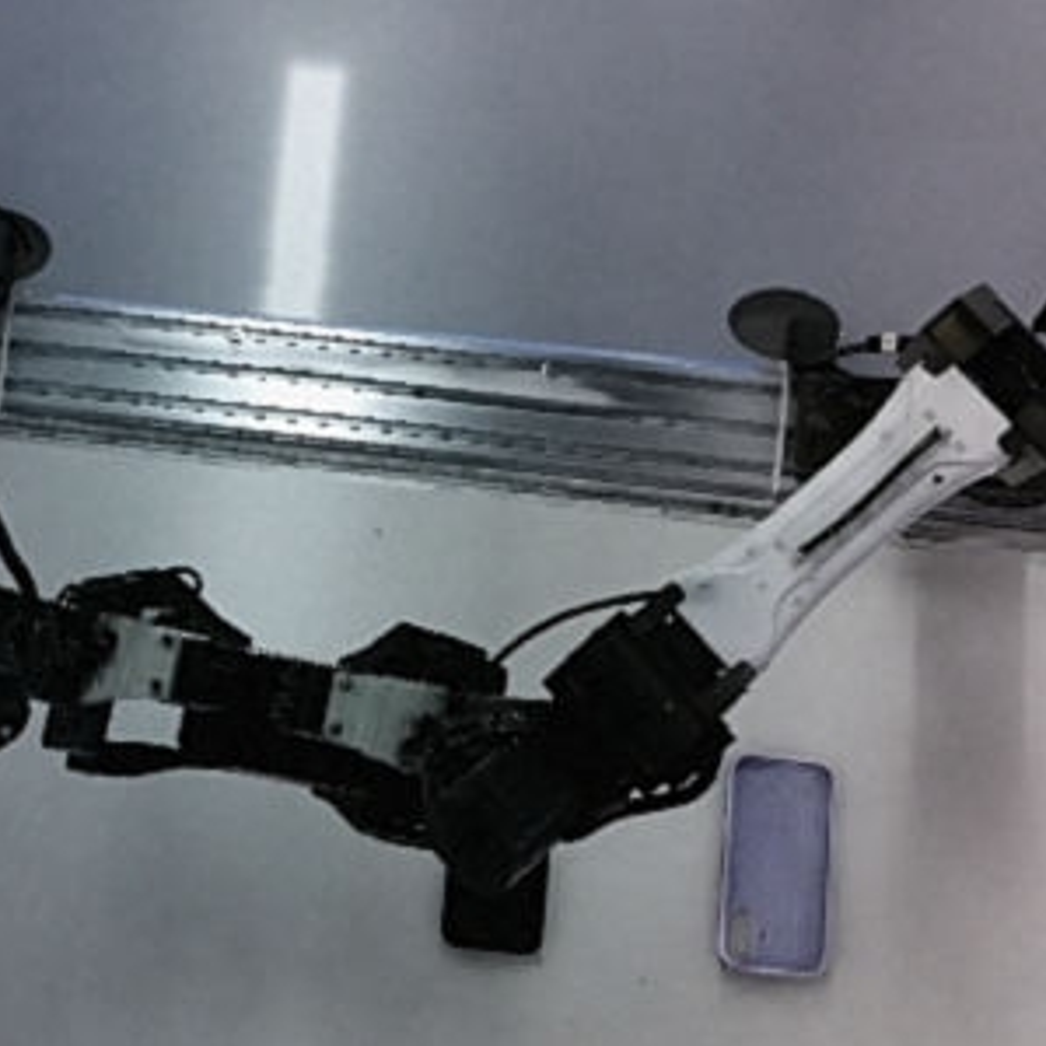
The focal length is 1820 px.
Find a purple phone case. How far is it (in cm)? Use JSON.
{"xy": [778, 890], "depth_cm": 128.7}
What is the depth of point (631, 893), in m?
1.291
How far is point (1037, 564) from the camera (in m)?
1.345
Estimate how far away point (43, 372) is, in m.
1.369
